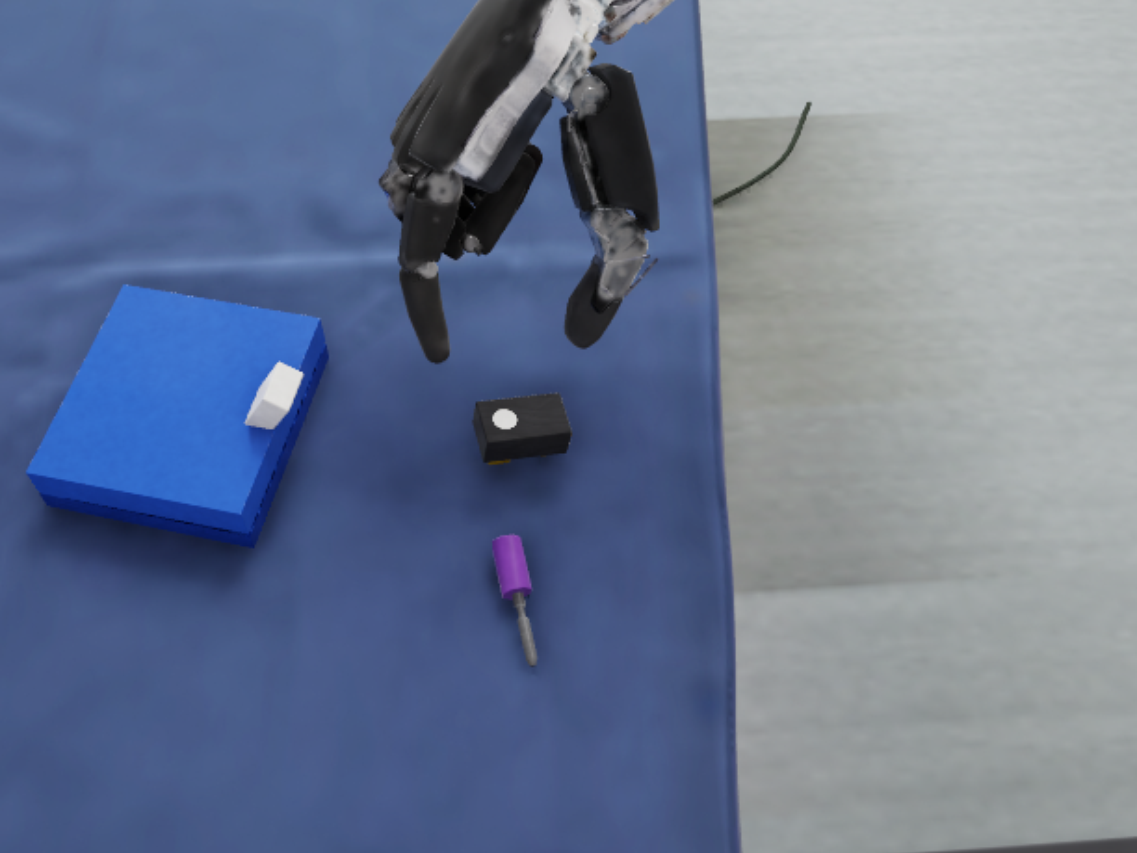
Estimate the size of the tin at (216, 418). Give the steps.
Real span ≈ 10.6 cm
Edge pixels: (69, 388), (298, 436)
Span in pixels = √((298 - 69)² + (436 - 388)²) = 234 px
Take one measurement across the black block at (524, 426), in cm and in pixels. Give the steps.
Real span ≈ 4.3 cm
Edge pixels: (475, 435), (568, 419)
Span in pixels = √((568 - 475)² + (435 - 419)²) = 94 px
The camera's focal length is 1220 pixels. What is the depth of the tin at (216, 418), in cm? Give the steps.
Distance = focal length · real span / span in pixels = 1220 · 10.6 / 234 = 55.3 cm
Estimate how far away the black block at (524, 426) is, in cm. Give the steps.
Distance = focal length · real span / span in pixels = 1220 · 4.3 / 94 = 55.8 cm
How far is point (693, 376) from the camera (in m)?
0.604
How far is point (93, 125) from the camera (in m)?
0.690
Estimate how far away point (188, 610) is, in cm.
53.5
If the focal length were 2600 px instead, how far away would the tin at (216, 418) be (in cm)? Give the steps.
Distance = focal length · real span / span in pixels = 2600 · 10.6 / 234 = 117.8 cm
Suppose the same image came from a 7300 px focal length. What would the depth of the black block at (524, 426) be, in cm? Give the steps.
Distance = focal length · real span / span in pixels = 7300 · 4.3 / 94 = 333.9 cm
